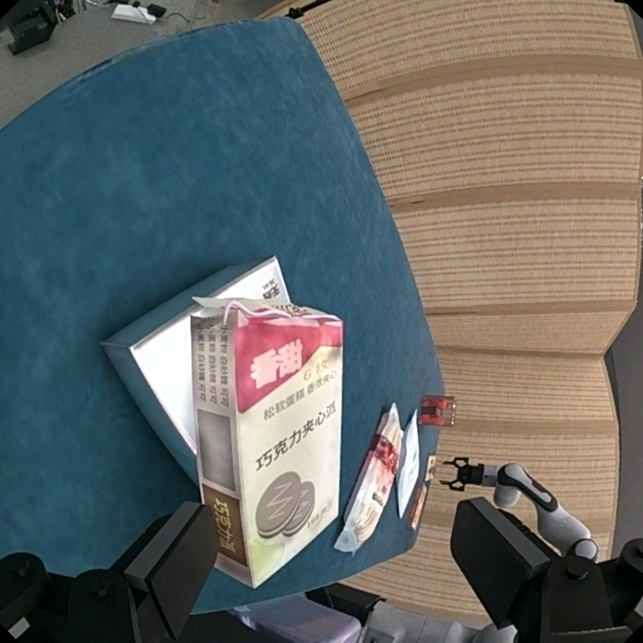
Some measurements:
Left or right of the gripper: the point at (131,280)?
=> left
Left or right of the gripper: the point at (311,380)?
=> left
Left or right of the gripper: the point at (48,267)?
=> left
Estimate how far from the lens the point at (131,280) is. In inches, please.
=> 6.3in
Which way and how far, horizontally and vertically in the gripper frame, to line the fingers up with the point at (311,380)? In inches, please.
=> left: 0.4in / up: 1.2in
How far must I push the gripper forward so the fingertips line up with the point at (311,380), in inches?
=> 4.2in
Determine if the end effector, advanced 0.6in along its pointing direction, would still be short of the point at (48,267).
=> yes
